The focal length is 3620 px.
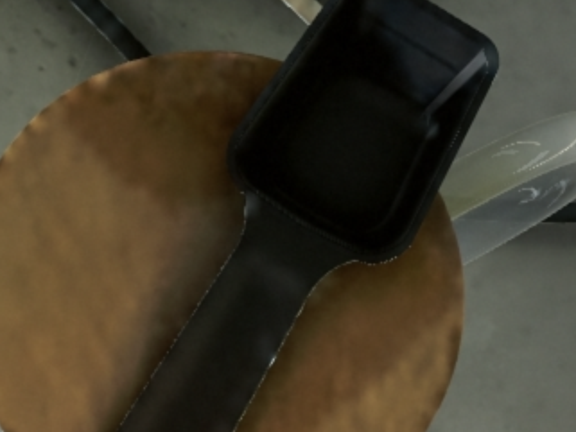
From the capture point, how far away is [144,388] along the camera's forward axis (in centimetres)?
79.2

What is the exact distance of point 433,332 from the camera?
2.656 ft

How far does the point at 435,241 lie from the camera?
81.4cm

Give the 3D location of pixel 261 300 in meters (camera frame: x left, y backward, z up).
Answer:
(0.006, -0.793, -0.018)

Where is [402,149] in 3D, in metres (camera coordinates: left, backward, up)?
(-0.026, -0.810, 0.015)

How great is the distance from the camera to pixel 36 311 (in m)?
0.80

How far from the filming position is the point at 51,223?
0.81 m

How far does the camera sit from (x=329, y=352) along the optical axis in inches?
31.76

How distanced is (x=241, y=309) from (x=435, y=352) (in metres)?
0.05

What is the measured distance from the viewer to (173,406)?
0.79 metres

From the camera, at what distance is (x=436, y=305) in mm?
811

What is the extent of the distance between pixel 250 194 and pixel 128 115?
0.134 ft

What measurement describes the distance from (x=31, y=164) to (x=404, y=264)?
0.09 meters

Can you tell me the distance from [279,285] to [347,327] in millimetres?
24
